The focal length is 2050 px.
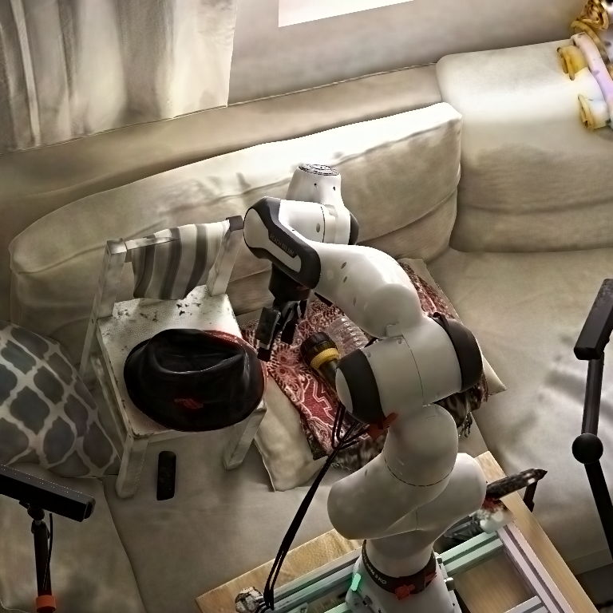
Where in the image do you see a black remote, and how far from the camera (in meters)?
(167, 473), 4.065 meters

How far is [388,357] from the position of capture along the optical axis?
2.958 meters

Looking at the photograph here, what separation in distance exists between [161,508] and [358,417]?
3.680ft

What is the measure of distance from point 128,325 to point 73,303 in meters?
0.181

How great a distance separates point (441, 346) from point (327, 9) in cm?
132.4

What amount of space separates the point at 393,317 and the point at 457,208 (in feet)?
4.488

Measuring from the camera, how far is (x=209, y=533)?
3.956m

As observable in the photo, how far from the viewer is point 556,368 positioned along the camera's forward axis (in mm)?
4208

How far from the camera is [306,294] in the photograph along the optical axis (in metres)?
3.427

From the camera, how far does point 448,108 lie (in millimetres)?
4093

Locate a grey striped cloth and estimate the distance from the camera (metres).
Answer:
(157, 282), 3.804 metres

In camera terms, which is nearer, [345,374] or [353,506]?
[345,374]

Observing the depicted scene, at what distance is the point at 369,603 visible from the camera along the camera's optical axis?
11.411 feet

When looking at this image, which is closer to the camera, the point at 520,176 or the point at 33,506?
the point at 33,506

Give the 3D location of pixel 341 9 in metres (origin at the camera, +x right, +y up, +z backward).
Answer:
(0.069, 0.594, -4.113)

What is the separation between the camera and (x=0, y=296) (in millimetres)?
4238

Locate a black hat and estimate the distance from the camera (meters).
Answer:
(231, 368), 3.761 meters

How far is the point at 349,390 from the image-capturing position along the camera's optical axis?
295.7 centimetres

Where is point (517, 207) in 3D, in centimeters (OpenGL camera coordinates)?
(44.2, 20.8, -430.3)

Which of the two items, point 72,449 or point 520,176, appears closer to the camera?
point 72,449
